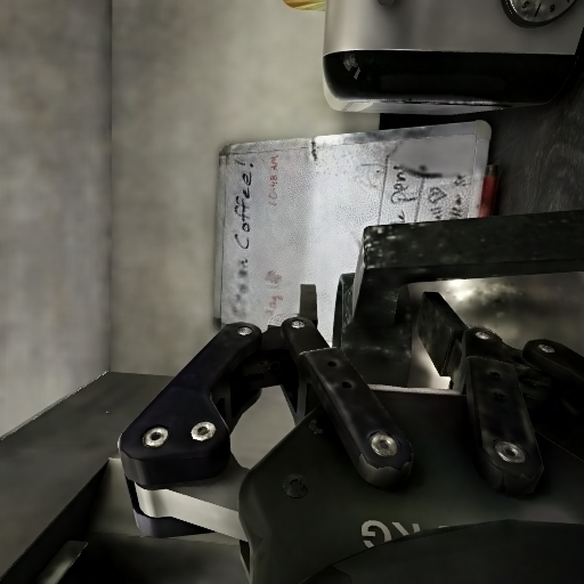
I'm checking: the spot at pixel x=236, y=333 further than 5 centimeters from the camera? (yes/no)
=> yes
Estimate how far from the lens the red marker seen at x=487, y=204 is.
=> 35.9 centimeters
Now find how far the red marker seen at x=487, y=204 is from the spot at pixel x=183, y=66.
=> 46.9 centimeters
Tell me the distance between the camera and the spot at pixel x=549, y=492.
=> 7.0 centimeters
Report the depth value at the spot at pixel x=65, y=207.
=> 44.9 centimeters
